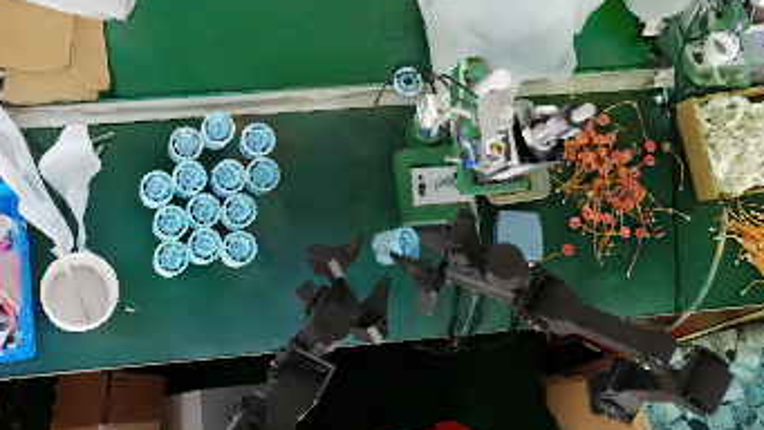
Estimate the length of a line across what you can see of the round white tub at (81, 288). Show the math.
Actual size ≈ 12.1 cm
Endpoints: (51, 318), (107, 263)
Apparent size = sqrt((107 - 51)^2 + (318 - 263)^2) = 78 px
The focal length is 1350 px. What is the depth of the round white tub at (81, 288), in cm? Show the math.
Distance from the camera = focal length * actual size / apparent size = 1350 * 12.1 / 78 = 209.4 cm
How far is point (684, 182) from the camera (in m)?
2.429
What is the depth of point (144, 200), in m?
2.227
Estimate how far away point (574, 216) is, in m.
2.376
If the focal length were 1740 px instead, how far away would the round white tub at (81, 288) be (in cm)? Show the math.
Distance from the camera = focal length * actual size / apparent size = 1740 * 12.1 / 78 = 269.9 cm
